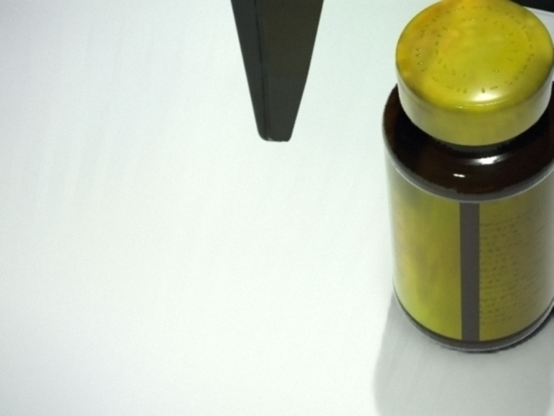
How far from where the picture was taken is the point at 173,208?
538 millimetres

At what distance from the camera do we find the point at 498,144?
1.404 feet

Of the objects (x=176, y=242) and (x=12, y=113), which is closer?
(x=176, y=242)

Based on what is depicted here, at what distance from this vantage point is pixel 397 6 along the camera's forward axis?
1.909ft

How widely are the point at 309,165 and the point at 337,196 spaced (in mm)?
16

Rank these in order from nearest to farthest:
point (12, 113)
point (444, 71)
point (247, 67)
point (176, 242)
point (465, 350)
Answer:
point (247, 67) < point (444, 71) < point (465, 350) < point (176, 242) < point (12, 113)

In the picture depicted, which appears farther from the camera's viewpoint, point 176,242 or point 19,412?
point 176,242

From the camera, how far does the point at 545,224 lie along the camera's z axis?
454 millimetres

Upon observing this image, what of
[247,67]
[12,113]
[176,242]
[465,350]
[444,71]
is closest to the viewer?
[247,67]

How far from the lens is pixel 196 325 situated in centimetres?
51.0

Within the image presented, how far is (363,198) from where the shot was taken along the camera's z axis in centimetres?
53.3

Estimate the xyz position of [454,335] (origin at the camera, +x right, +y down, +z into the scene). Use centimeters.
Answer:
(5.2, 3.7, 48.7)

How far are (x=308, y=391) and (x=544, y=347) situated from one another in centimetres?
7.1

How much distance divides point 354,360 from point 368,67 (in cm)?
11.6

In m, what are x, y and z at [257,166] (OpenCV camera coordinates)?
(-0.006, -0.014, 0.545)

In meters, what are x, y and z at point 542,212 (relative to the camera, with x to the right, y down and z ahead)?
(0.071, 0.001, 0.447)

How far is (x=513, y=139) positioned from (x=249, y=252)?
0.123 meters

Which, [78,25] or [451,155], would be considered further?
[78,25]

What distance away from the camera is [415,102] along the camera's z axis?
0.420m

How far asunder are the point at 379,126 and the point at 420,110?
0.131 metres

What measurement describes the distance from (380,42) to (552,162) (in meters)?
0.150

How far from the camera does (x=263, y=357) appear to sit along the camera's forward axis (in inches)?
19.74

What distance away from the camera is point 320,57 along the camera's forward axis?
57.1 centimetres
